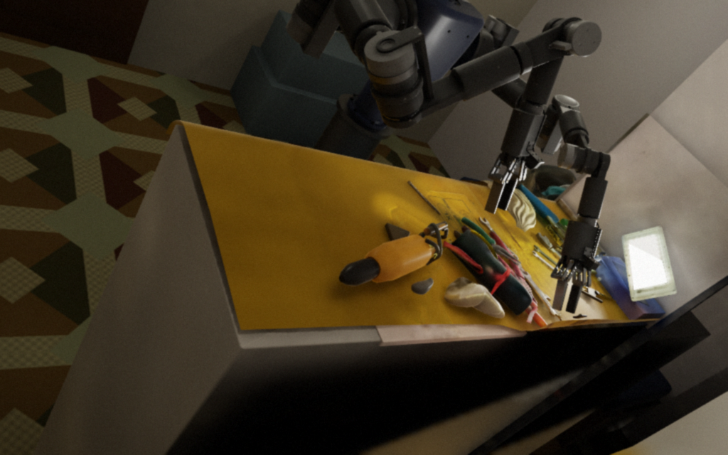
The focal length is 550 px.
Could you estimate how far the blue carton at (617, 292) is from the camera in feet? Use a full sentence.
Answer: The range from the camera to the blue carton at (617, 292) is 5 ft.
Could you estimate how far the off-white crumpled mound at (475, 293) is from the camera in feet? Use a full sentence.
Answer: The range from the camera to the off-white crumpled mound at (475, 293) is 4 ft.
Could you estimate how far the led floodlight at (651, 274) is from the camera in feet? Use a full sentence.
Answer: The range from the camera to the led floodlight at (651, 274) is 5 ft.
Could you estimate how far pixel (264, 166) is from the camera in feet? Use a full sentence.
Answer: The range from the camera to pixel (264, 166) is 3 ft.
